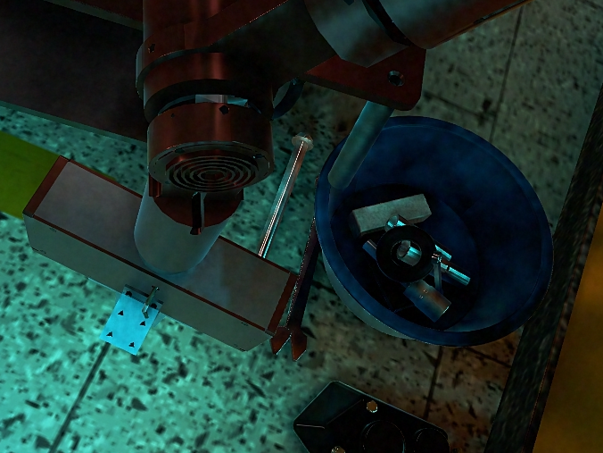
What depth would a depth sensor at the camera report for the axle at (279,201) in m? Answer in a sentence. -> The axle at (279,201) has a depth from the camera of 0.651 m.
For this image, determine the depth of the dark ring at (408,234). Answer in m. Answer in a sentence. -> Measured from the camera, the dark ring at (408,234) is 0.625 m away.
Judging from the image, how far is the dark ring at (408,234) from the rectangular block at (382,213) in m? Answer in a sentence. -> The estimated distance from the rectangular block at (382,213) to the dark ring at (408,234) is 0.047 m.
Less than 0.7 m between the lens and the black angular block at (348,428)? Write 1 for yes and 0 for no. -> 1
